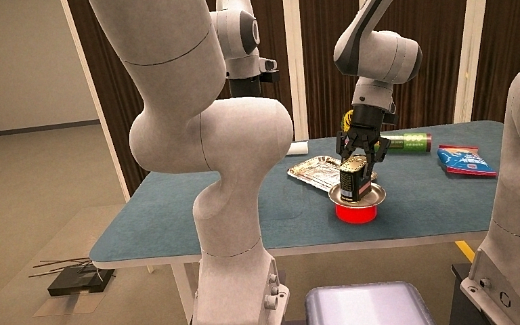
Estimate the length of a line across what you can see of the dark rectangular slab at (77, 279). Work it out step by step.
Actual size ~ 30.2 cm
Endpoints: (52, 281), (110, 277)
Apparent size = sqrt((110 - 52)**2 + (281 - 277)**2) = 58 px
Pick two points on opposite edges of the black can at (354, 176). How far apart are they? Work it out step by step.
Actual size ~ 12.7 cm
Endpoints: (354, 155), (356, 203)
Apparent size = sqrt((356 - 354)**2 + (203 - 155)**2) = 48 px
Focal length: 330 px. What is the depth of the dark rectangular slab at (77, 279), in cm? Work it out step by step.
Distance from the camera = focal length * actual size / apparent size = 330 * 30.2 / 58 = 171.8 cm
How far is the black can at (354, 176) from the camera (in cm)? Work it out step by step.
Distance from the camera = focal length * actual size / apparent size = 330 * 12.7 / 48 = 87.3 cm
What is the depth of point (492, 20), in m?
1.359
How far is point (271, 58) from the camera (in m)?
1.510
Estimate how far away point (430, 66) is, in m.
1.541
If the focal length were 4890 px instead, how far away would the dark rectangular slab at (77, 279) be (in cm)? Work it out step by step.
Distance from the camera = focal length * actual size / apparent size = 4890 * 30.2 / 58 = 2546.2 cm
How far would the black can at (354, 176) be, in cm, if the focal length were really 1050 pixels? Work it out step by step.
Distance from the camera = focal length * actual size / apparent size = 1050 * 12.7 / 48 = 277.8 cm
